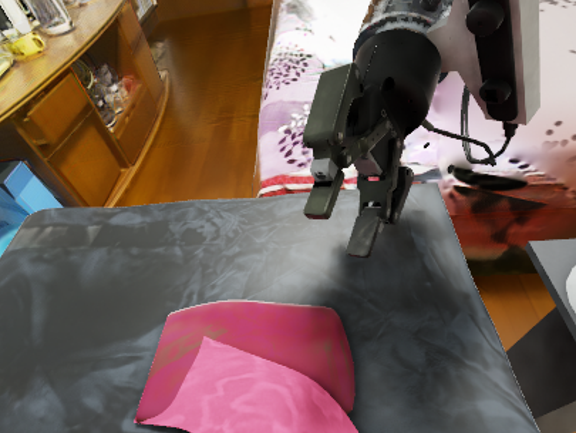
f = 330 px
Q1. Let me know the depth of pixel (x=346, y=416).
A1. Roughly 0.290 m from the viewpoint.

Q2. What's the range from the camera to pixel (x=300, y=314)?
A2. Somewhere near 0.380 m.

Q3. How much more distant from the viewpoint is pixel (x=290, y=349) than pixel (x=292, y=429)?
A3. Approximately 0.063 m.

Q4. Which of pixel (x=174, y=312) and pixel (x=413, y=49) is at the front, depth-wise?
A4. The closer one is pixel (x=413, y=49).

